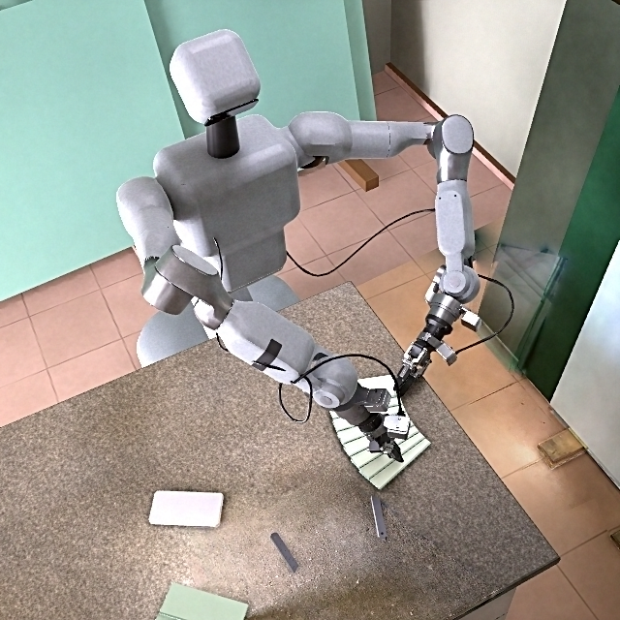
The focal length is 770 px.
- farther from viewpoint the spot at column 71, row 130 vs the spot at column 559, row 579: The spot at column 71, row 130.
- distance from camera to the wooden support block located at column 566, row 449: 8.1 ft.
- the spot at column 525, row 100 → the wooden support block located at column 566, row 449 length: 4.6 ft.
